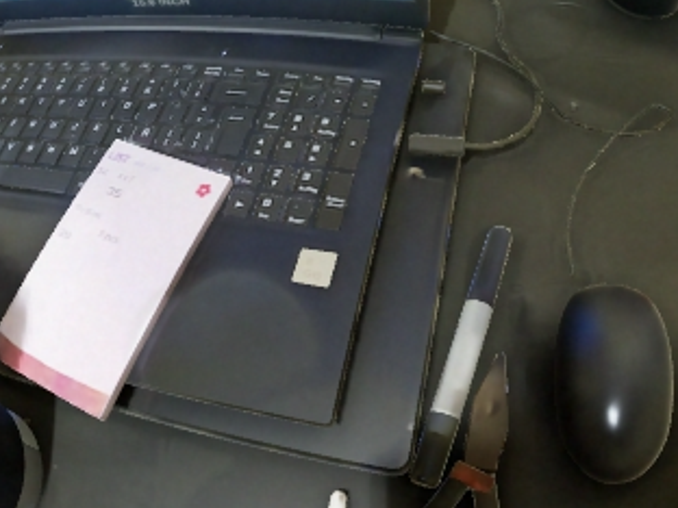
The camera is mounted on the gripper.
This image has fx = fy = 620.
the spot at pixel [385, 109] distance from viewpoint:
33.6 cm.
depth at the spot at pixel [51, 305]:
29.9 cm.
the spot at pixel [394, 64] depth (from camera):
35.2 cm.
foreground pick, the spot at pixel [192, 378] vs the spot at pixel [642, 461]:
The spot at pixel [642, 461].
the spot at pixel [411, 283] depth:
30.3 cm.
